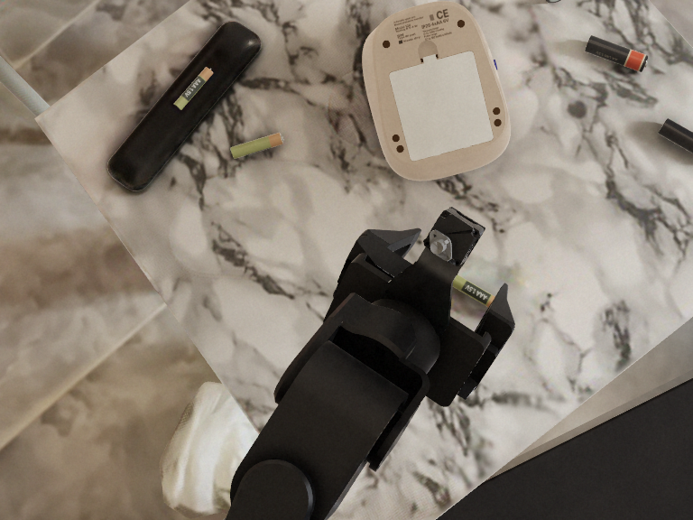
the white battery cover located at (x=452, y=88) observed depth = 756 millimetres.
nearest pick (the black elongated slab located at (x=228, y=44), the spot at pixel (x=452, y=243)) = The spot at pixel (x=452, y=243).
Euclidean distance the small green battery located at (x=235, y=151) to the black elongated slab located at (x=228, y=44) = 93 millimetres.
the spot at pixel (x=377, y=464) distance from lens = 555 millimetres.
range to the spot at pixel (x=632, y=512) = 924 millimetres.
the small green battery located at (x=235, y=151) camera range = 803 millimetres.
